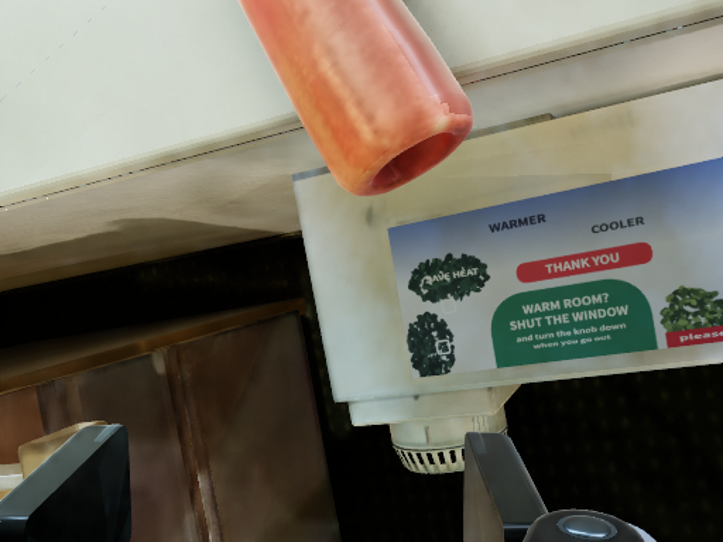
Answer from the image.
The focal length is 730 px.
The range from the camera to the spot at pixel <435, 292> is 35 centimeters.
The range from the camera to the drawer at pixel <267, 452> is 86 centimeters.
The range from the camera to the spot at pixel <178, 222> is 53 centimeters.
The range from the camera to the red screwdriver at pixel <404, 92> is 14 centimeters.
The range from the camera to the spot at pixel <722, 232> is 31 centimeters.
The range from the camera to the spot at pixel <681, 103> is 31 centimeters.
